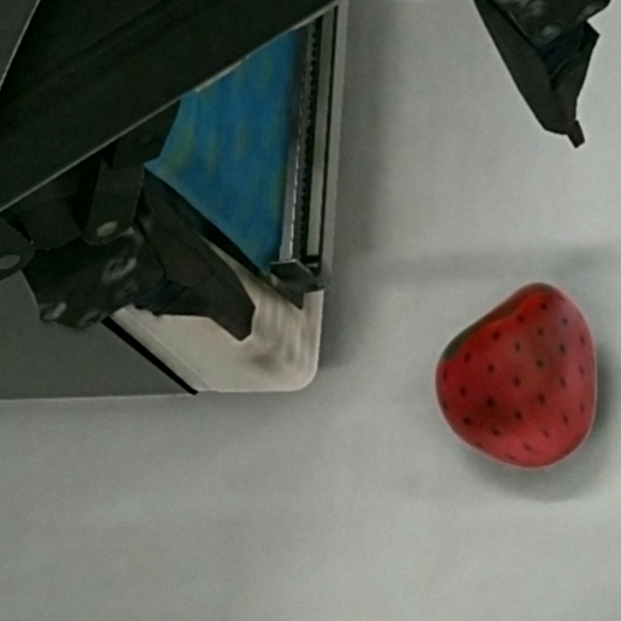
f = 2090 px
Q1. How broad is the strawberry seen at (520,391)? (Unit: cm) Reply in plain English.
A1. About 4.6 cm.

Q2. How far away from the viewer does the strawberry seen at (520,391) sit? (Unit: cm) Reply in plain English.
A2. The camera is 55.6 cm from the strawberry seen at (520,391).

